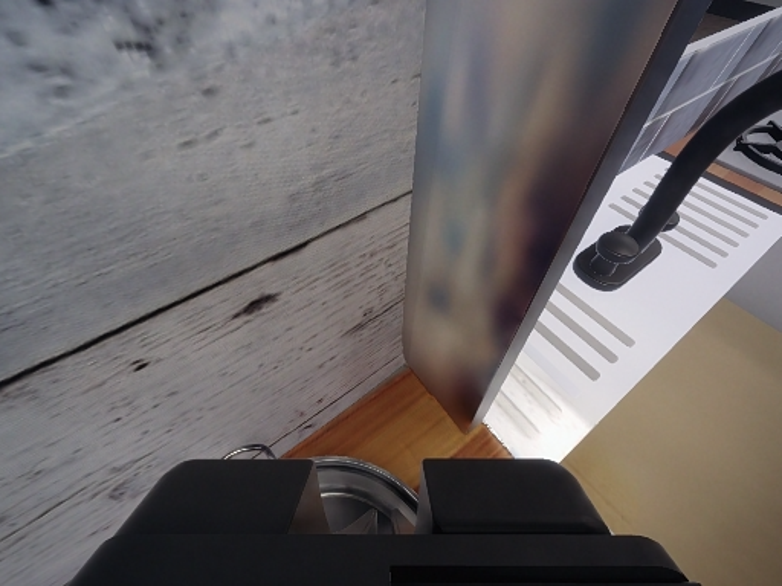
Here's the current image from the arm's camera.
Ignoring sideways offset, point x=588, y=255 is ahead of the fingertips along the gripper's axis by 130 millimeters.
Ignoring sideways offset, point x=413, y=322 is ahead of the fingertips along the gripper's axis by 42 millimeters.
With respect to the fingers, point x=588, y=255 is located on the right.
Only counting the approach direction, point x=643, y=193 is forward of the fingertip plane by 201 millimeters.
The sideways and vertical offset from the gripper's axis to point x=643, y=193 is 221 millimeters right and 127 millimeters up.
